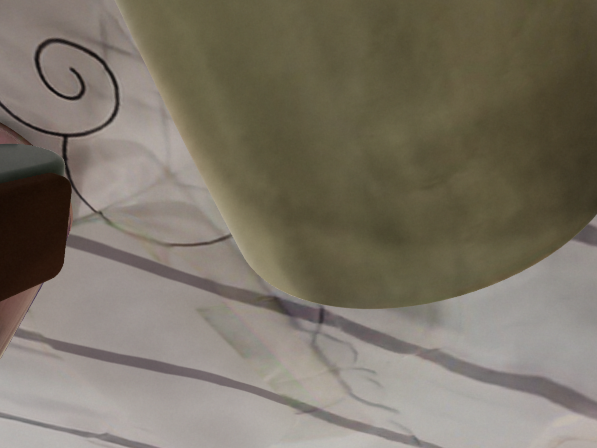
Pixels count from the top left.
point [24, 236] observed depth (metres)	0.094
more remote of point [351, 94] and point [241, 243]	point [241, 243]
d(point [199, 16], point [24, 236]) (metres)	0.044
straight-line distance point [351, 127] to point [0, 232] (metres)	0.053
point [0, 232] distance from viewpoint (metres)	0.089
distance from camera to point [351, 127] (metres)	0.081
